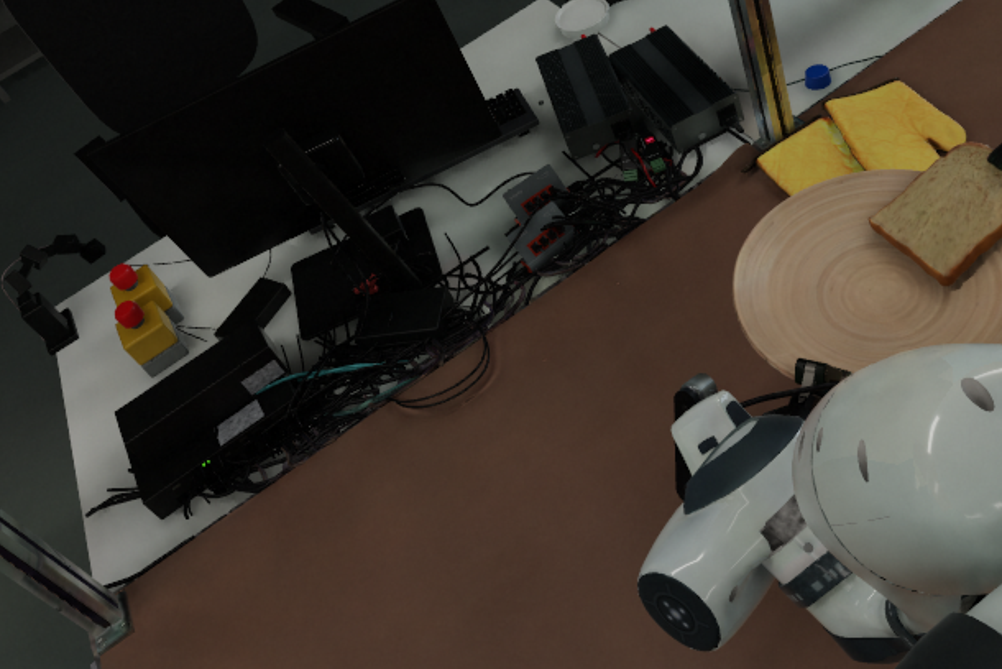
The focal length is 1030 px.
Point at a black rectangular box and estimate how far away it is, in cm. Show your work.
Position in the image: (199, 401)
Endpoints: (133, 471), (287, 367)
Size in the image = sqrt((287 - 133)^2 + (471 - 367)^2) = 186 px
True size ≈ 26.0 cm
Depth = focal length * true size / size in the image = 1030 * 26.0 / 186 = 144.0 cm
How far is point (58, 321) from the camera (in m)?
1.791
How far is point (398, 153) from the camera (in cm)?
157.1
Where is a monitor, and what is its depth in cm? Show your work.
Position in the image: (391, 59)
Endpoints: (185, 253), (487, 106)
Size in the image = sqrt((487 - 185)^2 + (253 - 106)^2) = 336 px
True size ≈ 52.0 cm
Depth = focal length * true size / size in the image = 1030 * 52.0 / 336 = 159.4 cm
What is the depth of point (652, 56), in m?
1.743
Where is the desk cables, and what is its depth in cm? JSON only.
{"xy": [350, 367], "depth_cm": 150.2}
